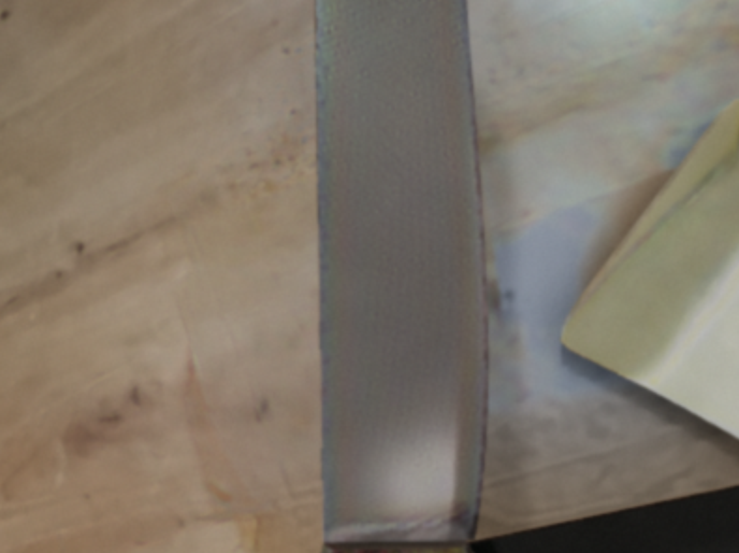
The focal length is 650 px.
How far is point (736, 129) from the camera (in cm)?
23.1
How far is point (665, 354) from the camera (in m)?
0.244
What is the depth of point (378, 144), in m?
0.108
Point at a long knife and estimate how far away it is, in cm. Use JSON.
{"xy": [390, 288], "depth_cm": 10.9}
